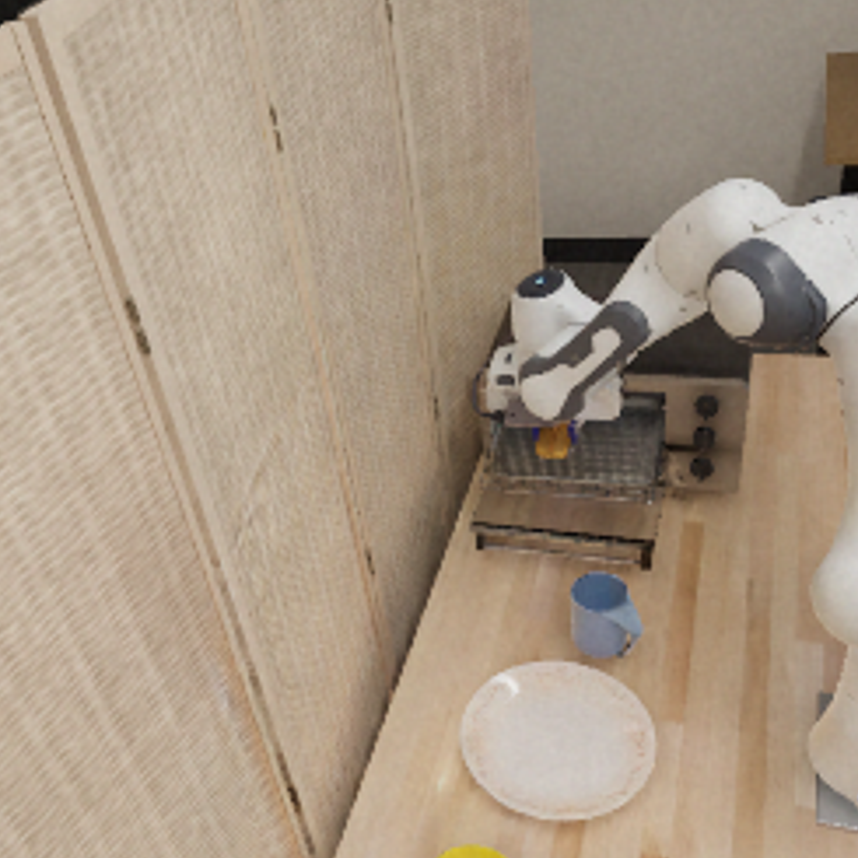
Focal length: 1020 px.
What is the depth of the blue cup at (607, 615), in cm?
145.0
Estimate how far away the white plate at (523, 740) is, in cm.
132.2
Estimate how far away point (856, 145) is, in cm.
263.1
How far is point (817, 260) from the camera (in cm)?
95.1
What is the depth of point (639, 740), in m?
1.335
